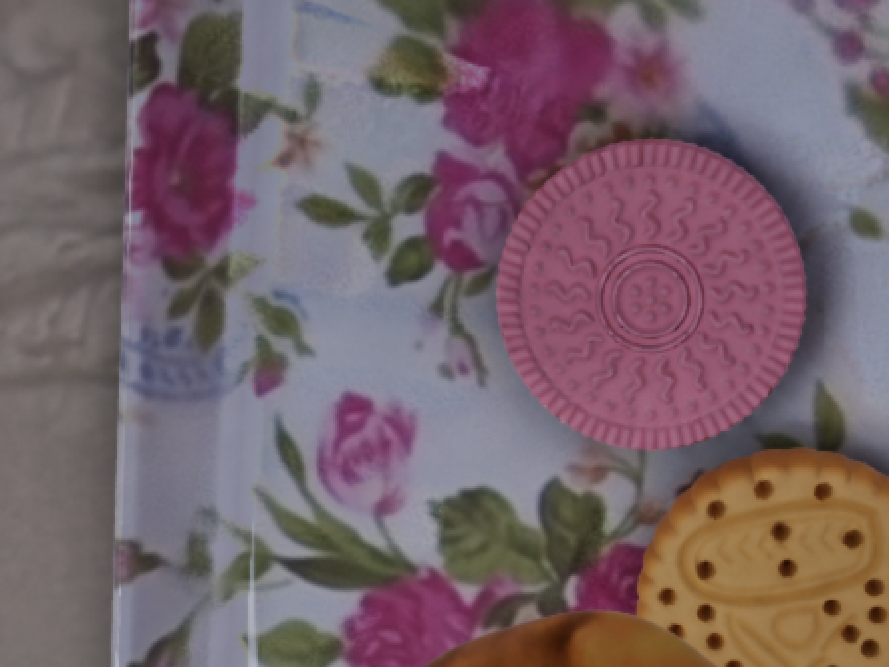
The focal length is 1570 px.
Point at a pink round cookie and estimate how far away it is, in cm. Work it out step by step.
Pixel: (634, 298)
Edges: (509, 355), (793, 233)
Apparent size = sqrt((793 - 509)^2 + (355 - 233)^2) = 309 px
Physical size: about 4.5 cm
Depth = focal length * physical size / apparent size = 1570 * 4.5 / 309 = 22.9 cm
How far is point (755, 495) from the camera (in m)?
0.234
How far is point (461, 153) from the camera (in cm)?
23.6
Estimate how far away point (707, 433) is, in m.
0.234
